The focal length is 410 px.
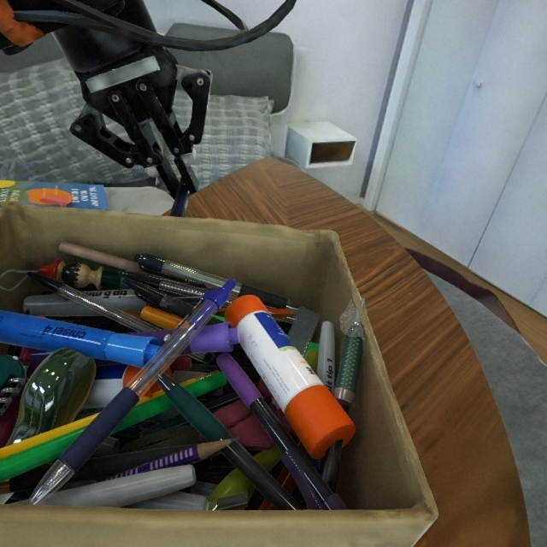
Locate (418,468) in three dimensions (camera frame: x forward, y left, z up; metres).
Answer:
(0.157, -0.056, -0.075)

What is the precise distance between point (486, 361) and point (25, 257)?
3.444ft

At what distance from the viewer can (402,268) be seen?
47.7 centimetres

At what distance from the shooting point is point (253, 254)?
1.004ft

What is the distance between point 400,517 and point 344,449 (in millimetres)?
103

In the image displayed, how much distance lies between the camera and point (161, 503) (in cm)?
18.0

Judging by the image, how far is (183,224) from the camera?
0.290 m

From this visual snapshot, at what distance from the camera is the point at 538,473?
80.3cm

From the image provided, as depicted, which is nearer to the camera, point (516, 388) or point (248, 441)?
point (248, 441)

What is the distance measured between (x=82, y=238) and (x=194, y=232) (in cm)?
8.1

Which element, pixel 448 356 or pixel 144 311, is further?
pixel 448 356

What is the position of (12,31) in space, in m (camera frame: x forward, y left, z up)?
(0.230, 0.147, 0.137)

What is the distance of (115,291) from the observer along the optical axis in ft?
0.941

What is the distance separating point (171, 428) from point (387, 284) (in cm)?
29.8

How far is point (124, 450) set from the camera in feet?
0.681

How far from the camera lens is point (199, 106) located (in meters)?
0.345

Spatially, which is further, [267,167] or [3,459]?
[267,167]
